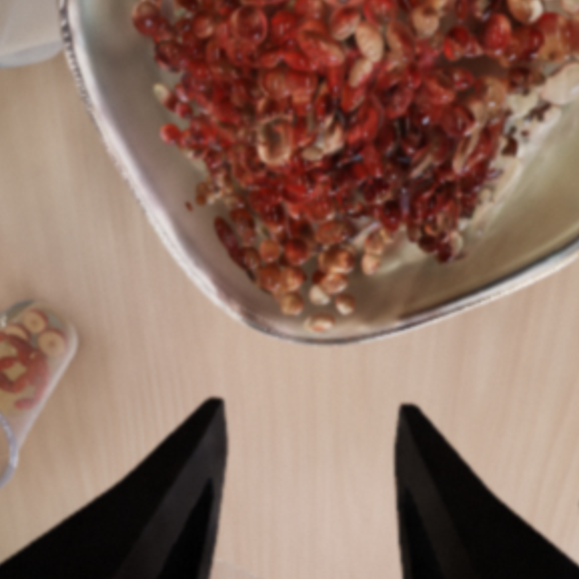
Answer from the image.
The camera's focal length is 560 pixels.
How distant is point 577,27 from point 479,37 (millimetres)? approx. 29 mm
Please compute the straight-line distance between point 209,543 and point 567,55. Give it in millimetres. approx. 160 mm
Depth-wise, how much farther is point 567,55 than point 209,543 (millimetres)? approx. 63 mm
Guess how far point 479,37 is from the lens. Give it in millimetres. approx. 154 mm
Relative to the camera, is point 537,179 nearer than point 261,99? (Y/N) N
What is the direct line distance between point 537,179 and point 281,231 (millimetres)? approx. 88 mm
